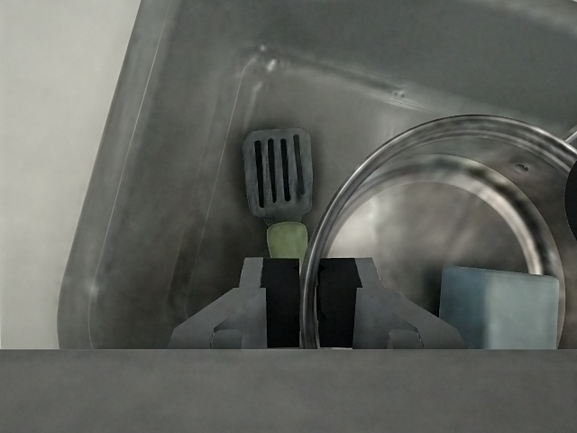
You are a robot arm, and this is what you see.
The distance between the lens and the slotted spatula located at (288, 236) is 19.6 centimeters.
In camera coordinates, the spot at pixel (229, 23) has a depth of 19.2 centimeters.
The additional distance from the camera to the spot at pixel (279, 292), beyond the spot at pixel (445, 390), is 4.2 centimeters.
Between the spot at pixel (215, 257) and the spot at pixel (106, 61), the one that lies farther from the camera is the spot at pixel (215, 257).
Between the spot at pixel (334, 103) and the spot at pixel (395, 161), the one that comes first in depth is the spot at pixel (395, 161).
